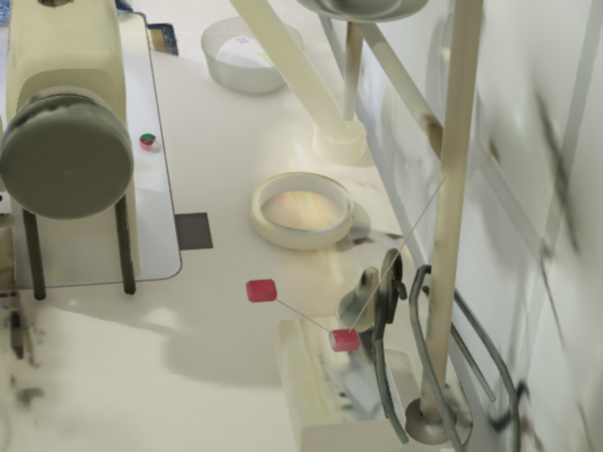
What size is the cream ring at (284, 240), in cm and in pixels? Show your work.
Actual span: about 9.2 cm
Opposite edges: (251, 210), (353, 210)
Span in the image = 353 - 251 = 102 px
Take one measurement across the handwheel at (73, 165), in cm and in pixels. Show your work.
Actual span: about 9.9 cm
Opposite edges: (18, 110), (113, 205)
Span in the image = sqrt((113 - 18)^2 + (205 - 110)^2) = 134 px
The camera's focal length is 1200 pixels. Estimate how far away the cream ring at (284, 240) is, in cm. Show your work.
Distance from the camera = focal length * actual span / span in the image = 1200 * 9.2 / 102 = 108.2 cm
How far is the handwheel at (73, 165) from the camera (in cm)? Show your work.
Distance from the camera = focal length * actual span / span in the image = 1200 * 9.9 / 134 = 88.7 cm
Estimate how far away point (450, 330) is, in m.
0.870
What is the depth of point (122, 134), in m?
0.872
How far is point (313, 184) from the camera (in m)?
1.135
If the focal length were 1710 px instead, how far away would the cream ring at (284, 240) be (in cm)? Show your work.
Distance from the camera = focal length * actual span / span in the image = 1710 * 9.2 / 102 = 154.2 cm
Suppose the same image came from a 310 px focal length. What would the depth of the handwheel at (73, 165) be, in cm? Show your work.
Distance from the camera = focal length * actual span / span in the image = 310 * 9.9 / 134 = 22.9 cm
